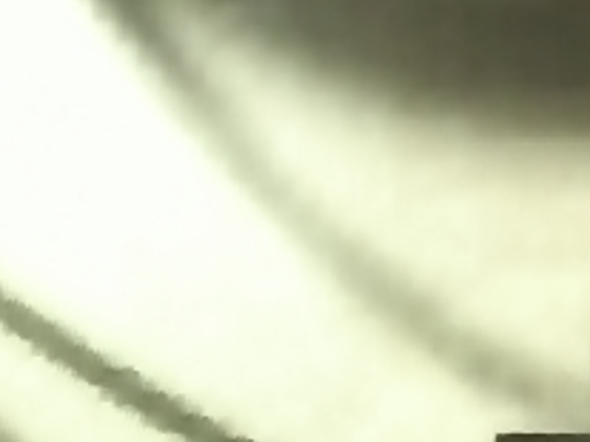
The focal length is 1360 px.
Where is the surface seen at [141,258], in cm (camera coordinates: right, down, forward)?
(-2.1, 0.5, 18.7)

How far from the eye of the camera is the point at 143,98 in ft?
0.600

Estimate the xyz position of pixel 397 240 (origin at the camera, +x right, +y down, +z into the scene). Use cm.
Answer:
(1.4, 0.3, 18.2)

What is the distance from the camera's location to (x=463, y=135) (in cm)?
17.8

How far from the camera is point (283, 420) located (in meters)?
0.189

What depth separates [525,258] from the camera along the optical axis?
180 mm

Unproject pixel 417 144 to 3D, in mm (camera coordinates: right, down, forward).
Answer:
(16, -10, 179)

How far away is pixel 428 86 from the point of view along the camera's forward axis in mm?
178

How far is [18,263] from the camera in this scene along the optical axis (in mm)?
189

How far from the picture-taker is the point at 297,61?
0.179 metres

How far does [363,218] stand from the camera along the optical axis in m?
0.182

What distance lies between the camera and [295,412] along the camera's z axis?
0.188 m
